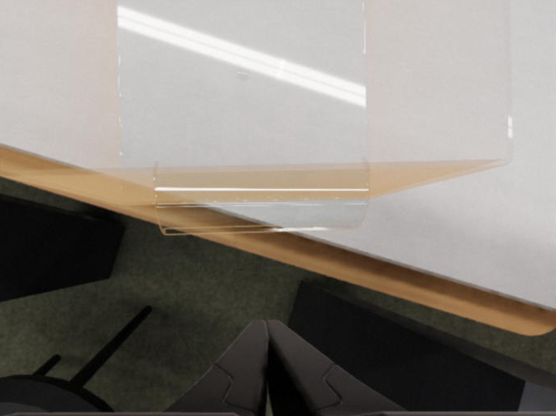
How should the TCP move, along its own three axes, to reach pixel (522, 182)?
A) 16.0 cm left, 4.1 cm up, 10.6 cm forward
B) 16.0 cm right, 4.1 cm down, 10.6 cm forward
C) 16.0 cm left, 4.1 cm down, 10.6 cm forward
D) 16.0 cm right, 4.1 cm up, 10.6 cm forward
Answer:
D
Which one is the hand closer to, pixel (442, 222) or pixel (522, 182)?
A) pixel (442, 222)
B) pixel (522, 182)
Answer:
A
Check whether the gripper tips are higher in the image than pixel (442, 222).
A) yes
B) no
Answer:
B
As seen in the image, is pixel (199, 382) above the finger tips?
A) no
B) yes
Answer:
A
